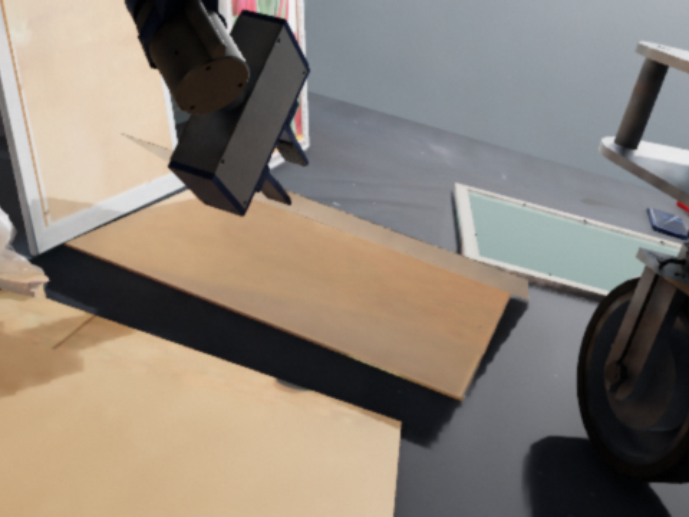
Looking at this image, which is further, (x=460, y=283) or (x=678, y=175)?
(x=460, y=283)

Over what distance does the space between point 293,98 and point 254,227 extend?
35.5cm

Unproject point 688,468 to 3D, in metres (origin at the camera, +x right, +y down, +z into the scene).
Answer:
(0.275, 0.168, 0.751)

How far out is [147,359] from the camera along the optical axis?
31.01 inches

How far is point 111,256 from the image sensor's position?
97.0 centimetres

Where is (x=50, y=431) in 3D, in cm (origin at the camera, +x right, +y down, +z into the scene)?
(-21.1, 12.5, 65.7)

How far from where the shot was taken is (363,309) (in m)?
1.016

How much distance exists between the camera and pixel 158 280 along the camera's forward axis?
94.8 cm

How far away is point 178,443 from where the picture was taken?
687mm

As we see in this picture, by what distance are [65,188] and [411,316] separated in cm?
40.1

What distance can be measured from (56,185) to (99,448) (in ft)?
1.284

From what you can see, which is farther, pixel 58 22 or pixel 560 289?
pixel 560 289

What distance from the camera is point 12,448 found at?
0.627m

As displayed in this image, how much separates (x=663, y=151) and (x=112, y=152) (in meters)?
0.605

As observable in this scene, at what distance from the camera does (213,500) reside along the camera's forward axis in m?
0.635

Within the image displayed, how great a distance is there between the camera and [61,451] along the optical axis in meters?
0.639

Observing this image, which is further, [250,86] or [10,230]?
[10,230]
